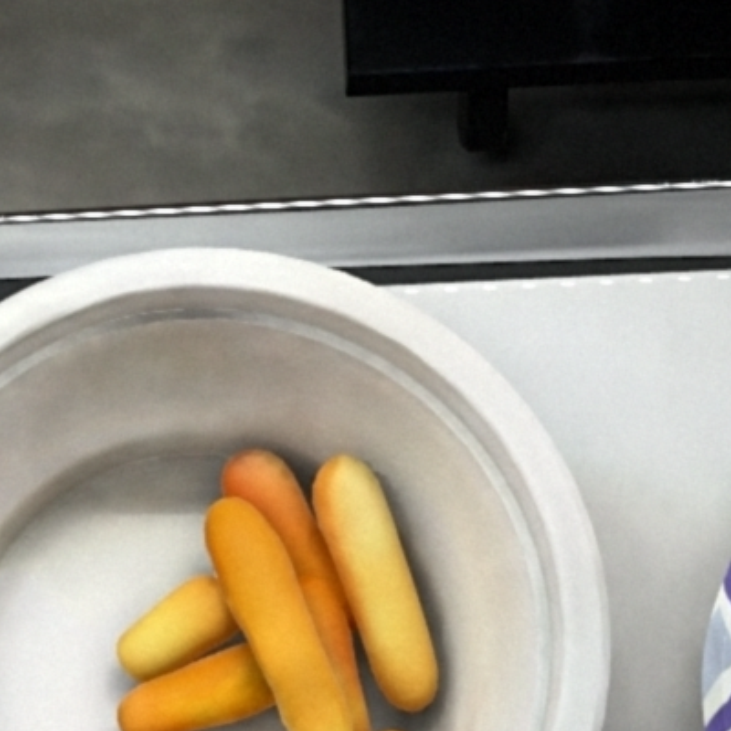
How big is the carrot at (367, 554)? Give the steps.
Real size: about 5.5 cm
Edges: (332, 458), (423, 708)
Size in pixels = sqrt((423 - 332)^2 + (708 - 458)^2) = 266 px
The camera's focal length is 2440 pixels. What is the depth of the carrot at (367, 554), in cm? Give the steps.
Depth = focal length * real size / size in pixels = 2440 * 5.5 / 266 = 50.5 cm
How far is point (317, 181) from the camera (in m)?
1.475
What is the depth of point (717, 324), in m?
0.543
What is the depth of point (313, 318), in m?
0.488
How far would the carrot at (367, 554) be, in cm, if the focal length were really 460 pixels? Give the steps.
Depth = focal length * real size / size in pixels = 460 * 5.5 / 266 = 9.5 cm
